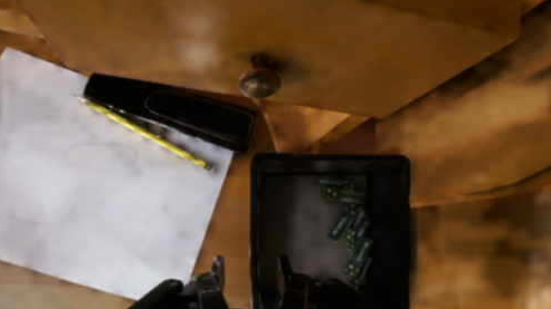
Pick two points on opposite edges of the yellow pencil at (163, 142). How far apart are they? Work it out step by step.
True span ≈ 18.3 cm
Edge pixels: (72, 94), (216, 171)
Apparent span = √((216 - 72)² + (171 - 94)²) = 163 px
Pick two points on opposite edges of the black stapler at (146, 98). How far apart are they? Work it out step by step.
True span ≈ 19.2 cm
Edge pixels: (88, 79), (252, 133)
Apparent span = √((252 - 88)² + (133 - 79)²) = 173 px
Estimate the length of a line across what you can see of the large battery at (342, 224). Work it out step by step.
True span ≈ 5.0 cm
Edge pixels: (332, 239), (356, 204)
Apparent span = √((356 - 332)² + (239 - 204)²) = 42 px
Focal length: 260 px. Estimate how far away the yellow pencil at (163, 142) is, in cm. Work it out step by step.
Distance = focal length · true span / apparent span = 260 · 18.3 / 163 = 29.2 cm
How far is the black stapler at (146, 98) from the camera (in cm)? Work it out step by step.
Distance = focal length · true span / apparent span = 260 · 19.2 / 173 = 28.9 cm
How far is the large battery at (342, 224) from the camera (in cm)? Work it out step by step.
Distance = focal length · true span / apparent span = 260 · 5.0 / 42 = 31.0 cm
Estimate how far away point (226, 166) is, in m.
0.315
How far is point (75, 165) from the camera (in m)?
0.283
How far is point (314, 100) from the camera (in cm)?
16.6
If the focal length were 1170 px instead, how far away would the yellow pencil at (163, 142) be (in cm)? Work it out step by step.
Distance = focal length · true span / apparent span = 1170 · 18.3 / 163 = 131.4 cm
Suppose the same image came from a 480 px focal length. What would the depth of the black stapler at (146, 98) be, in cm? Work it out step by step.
Distance = focal length · true span / apparent span = 480 · 19.2 / 173 = 53.3 cm
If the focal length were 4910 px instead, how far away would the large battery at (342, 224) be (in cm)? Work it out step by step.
Distance = focal length · true span / apparent span = 4910 · 5.0 / 42 = 584.5 cm
